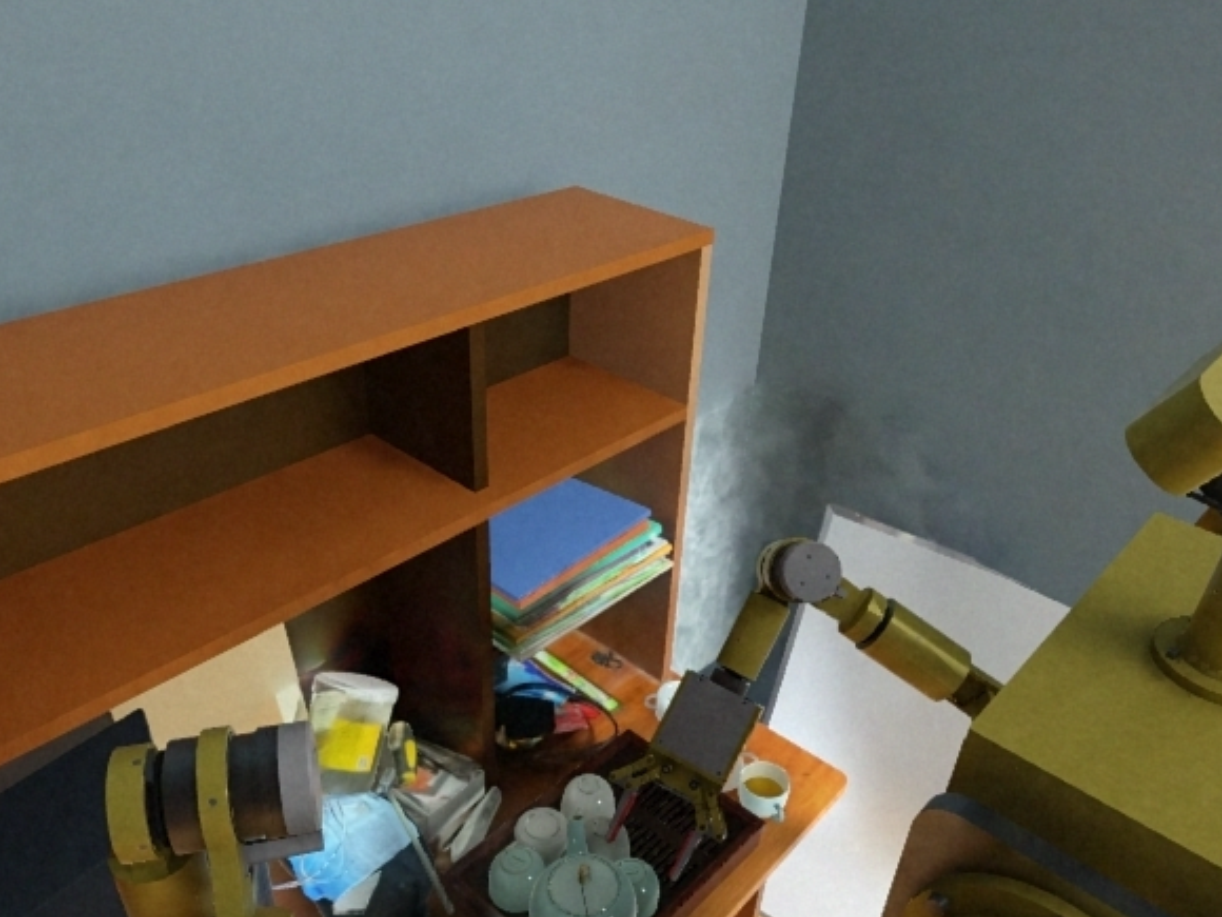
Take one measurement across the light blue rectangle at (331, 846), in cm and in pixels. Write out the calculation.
True size ≈ 13.0 cm
Endpoints: (296, 874), (389, 801)
Apparent size = √((389 − 296)² + (874 − 801)²) = 118 px
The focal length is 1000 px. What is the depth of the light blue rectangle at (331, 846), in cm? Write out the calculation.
Depth = focal length × true size / apparent size = 1000 × 13.0 / 118 = 110.2 cm
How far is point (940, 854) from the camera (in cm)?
50.3
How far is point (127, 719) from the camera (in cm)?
93.2
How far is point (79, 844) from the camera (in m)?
0.817
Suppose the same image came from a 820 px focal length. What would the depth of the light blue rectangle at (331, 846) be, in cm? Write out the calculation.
Depth = focal length × true size / apparent size = 820 × 13.0 / 118 = 90.3 cm
